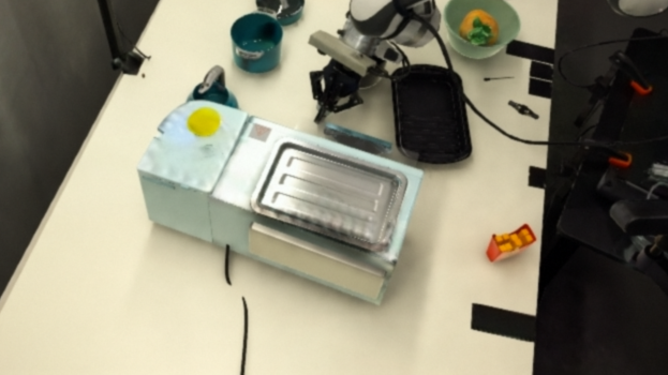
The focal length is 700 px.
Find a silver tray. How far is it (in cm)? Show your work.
Position in the image: (337, 193)
Edges: (262, 170), (397, 214)
Apparent span = √((397 - 262)² + (214 - 170)²) = 142 px
Actual span ≈ 23.0 cm
Depth = focal length × actual span / apparent span = 700 × 23.0 / 142 = 113.4 cm
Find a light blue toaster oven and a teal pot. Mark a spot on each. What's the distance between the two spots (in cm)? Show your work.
Light blue toaster oven: at (201, 201), depth ≈ 116.5 cm
Teal pot: at (250, 41), depth ≈ 159.4 cm
Gap across the image ≈ 34.0 cm
Depth gap = 159.4 - 116.5 = 42.9 cm
Distance = √(gap across the image² + depth gap²) = √(34.0² + 42.9²) = 54.7 cm
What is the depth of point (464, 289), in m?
1.27
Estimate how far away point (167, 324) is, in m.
1.22
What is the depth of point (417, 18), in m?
1.16
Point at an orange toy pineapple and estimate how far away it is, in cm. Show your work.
Position in the image: (479, 20)
Edges: (463, 20), (497, 37)
Apparent span = √((497 - 463)² + (37 - 20)²) = 38 px
Actual span ≈ 8.3 cm
Depth = focal length × actual span / apparent span = 700 × 8.3 / 38 = 152.9 cm
